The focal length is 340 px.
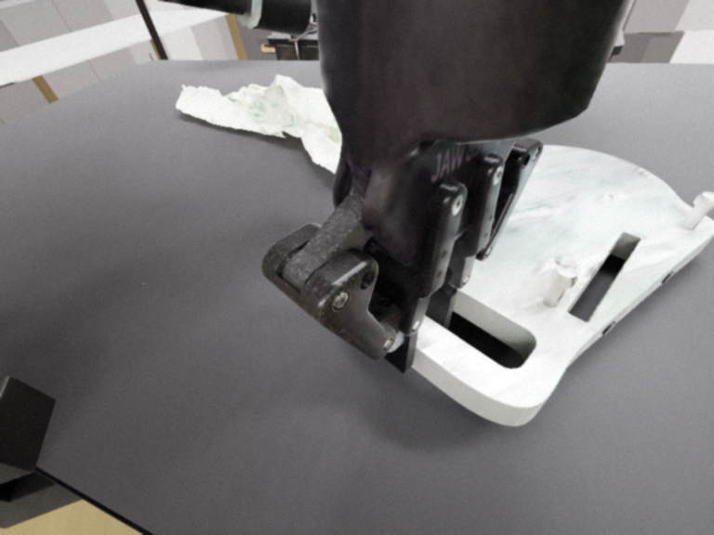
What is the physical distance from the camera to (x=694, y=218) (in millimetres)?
219

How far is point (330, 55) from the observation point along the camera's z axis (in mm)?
80

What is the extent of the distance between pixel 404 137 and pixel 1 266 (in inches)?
16.36

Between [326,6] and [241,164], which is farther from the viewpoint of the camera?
[241,164]

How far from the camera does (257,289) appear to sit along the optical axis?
262 millimetres

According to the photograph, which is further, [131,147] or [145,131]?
[145,131]

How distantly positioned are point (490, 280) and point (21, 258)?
412 millimetres

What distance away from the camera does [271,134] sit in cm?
43.8

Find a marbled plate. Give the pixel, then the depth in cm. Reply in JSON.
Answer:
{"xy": [639, 219], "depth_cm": 23.5}

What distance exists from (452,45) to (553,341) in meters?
0.155

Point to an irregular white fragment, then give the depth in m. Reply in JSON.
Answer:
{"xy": [243, 105], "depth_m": 0.502}

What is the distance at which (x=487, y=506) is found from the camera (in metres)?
0.156

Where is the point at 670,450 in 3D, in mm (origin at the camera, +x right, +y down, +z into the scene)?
(153, 89, 164)

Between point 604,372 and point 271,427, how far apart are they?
192 mm

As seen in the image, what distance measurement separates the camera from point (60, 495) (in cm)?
21.5

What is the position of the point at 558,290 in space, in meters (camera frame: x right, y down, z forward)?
(0.104, 0.012, 0.174)

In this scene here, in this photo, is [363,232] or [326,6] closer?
[326,6]

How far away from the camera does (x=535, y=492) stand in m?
0.158

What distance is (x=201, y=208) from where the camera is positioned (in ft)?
1.133
